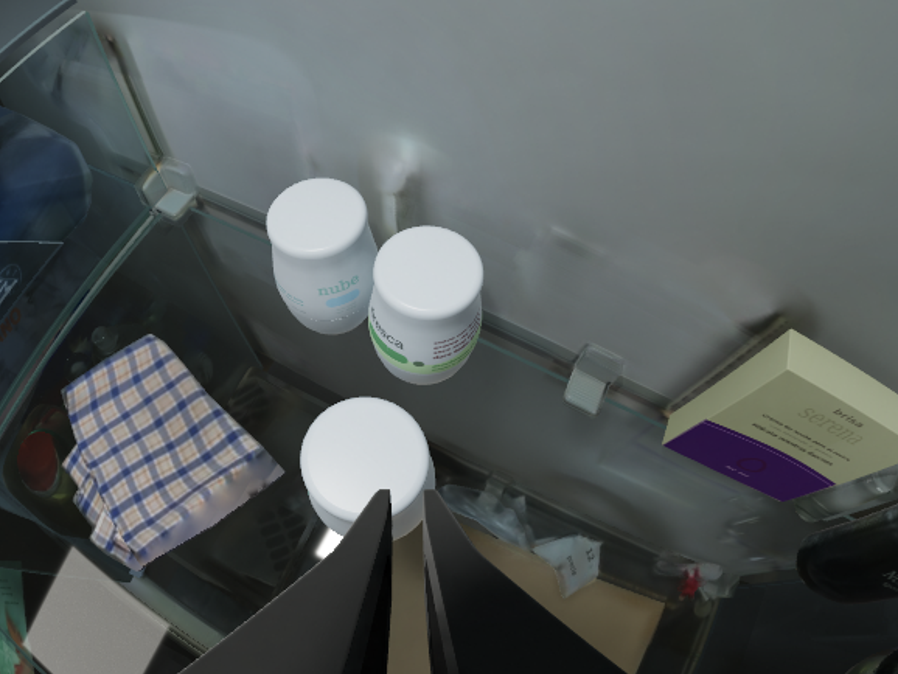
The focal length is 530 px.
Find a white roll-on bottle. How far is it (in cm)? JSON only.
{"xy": [440, 281], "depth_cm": 21.1}
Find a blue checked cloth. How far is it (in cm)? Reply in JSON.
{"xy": [151, 486], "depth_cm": 23.9}
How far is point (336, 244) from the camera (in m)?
0.217
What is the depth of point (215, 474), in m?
0.244
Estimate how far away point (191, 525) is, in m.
0.233
